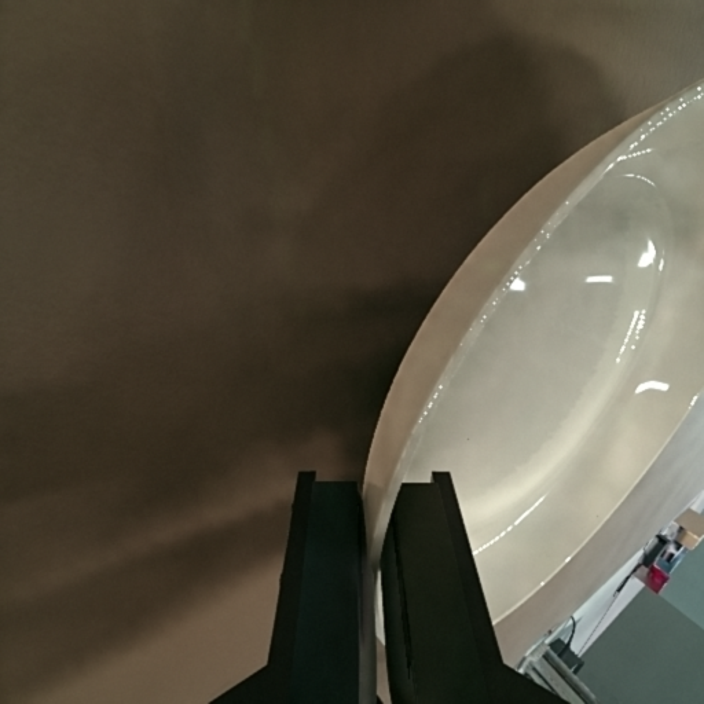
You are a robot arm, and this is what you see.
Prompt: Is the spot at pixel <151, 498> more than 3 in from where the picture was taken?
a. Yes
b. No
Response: a.

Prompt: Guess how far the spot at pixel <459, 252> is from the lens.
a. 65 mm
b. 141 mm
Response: b.

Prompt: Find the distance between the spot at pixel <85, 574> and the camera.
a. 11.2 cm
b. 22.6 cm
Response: a.

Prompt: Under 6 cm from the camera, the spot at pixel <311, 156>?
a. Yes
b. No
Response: b.

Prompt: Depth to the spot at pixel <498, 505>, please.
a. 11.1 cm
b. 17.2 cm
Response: b.

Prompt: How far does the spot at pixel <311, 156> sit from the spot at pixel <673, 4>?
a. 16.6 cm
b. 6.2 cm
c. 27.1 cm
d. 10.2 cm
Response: a.

